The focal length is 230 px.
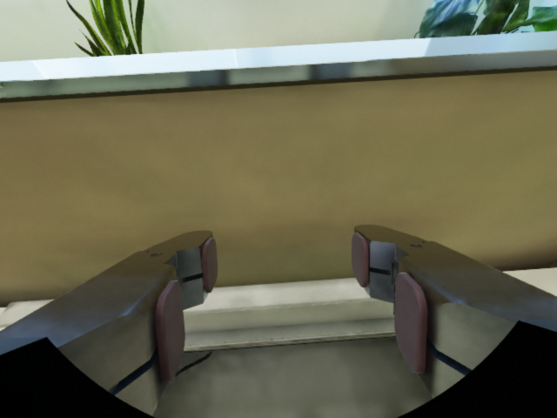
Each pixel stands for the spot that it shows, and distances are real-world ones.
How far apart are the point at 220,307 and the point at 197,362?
181 millimetres

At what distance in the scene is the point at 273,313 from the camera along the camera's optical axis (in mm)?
257

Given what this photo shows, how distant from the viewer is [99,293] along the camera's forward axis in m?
0.071

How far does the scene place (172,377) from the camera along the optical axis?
0.247 feet

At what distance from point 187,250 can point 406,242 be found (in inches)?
4.44

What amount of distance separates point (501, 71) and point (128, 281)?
203mm

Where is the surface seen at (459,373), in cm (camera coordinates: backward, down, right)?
(-6.1, 4.3, 4.8)

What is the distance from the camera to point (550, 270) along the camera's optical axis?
324 millimetres

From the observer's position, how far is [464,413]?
0.012m

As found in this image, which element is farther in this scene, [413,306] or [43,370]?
[413,306]

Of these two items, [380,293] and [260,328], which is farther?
[260,328]

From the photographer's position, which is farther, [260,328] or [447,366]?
[260,328]

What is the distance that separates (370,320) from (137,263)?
0.278 meters

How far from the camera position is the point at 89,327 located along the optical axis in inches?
2.11

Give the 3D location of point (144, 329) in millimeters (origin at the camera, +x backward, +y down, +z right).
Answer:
(-64, 34, -37)

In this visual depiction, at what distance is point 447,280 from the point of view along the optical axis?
0.234ft

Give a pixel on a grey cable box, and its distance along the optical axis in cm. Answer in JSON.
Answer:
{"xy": [320, 340], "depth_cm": 27.6}

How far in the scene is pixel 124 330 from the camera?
0.194 feet
